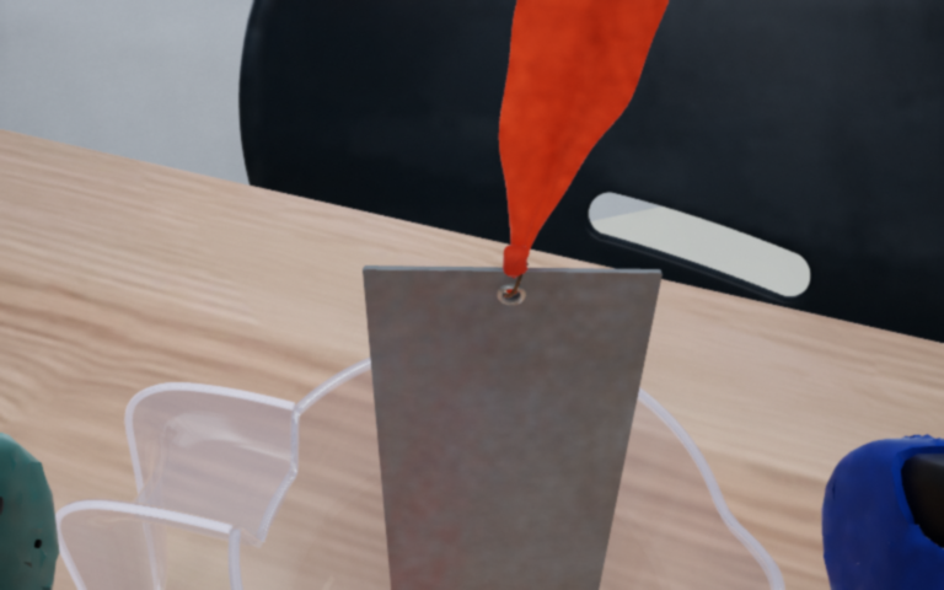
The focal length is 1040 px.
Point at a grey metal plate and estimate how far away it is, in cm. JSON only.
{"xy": [471, 467], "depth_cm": 18.4}
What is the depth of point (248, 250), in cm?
37.1
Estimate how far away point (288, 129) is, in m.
0.492
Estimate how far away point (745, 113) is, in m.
0.451
